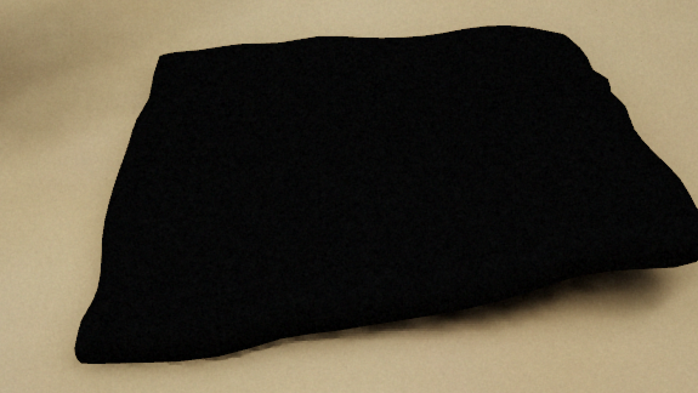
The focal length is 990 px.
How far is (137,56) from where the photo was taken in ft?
1.29

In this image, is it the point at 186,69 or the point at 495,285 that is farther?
the point at 186,69

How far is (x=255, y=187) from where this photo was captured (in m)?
0.31

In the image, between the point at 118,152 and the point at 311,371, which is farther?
the point at 118,152

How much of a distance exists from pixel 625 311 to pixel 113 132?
7.19 inches

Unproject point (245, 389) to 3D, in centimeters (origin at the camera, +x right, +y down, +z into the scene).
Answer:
(-2.7, 5.0, 26.0)

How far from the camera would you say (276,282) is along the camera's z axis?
272 millimetres

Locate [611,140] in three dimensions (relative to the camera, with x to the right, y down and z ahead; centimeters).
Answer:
(7.7, -1.7, 30.0)

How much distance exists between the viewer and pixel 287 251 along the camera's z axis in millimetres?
282

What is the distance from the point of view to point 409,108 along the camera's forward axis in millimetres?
338

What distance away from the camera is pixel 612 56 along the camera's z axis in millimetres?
391

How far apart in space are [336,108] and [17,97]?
0.13 meters

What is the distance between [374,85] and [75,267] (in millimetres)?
125

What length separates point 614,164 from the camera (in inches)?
11.41

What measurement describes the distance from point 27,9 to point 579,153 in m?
0.26

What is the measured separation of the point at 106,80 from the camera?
1.244 ft
